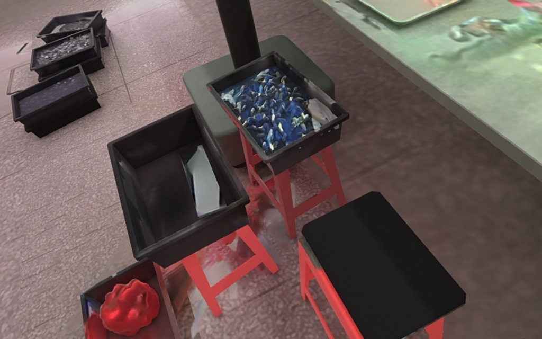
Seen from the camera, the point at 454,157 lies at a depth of 1.50 metres.
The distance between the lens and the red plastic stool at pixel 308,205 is 1.33 metres.
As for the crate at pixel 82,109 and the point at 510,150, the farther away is the crate at pixel 82,109.
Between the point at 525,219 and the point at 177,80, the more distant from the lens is the point at 177,80.
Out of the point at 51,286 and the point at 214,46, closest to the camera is the point at 51,286.
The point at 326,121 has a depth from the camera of 1.04 metres.
